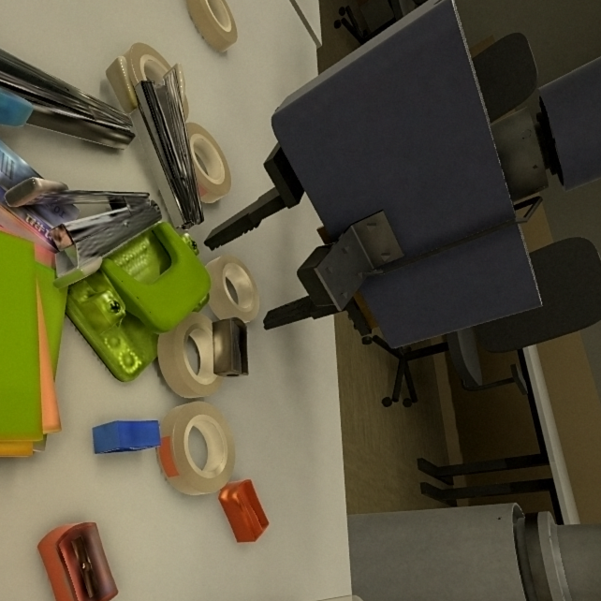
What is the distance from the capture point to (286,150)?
0.240 m

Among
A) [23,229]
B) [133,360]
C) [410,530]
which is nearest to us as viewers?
[23,229]

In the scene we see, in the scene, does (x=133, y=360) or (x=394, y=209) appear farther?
(x=394, y=209)

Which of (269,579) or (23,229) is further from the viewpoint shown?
(269,579)

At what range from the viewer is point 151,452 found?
0.220 m

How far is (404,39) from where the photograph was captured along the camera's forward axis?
0.211 metres

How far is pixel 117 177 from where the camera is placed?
27.3cm

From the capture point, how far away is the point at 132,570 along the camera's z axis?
0.186 m

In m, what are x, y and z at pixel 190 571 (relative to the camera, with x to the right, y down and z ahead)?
(-0.056, 0.139, 0.213)

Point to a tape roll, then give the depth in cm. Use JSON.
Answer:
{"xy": [191, 476], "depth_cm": 22.0}

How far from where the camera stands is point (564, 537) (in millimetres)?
521

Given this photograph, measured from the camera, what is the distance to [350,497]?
1.947 m

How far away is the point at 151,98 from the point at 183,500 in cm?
23.0

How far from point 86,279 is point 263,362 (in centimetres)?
15.2

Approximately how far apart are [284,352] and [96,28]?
23.7cm

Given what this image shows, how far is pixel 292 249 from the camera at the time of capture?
443mm

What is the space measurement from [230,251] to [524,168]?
0.632ft

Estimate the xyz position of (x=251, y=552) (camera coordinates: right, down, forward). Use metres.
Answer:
(-0.029, 0.153, 0.256)
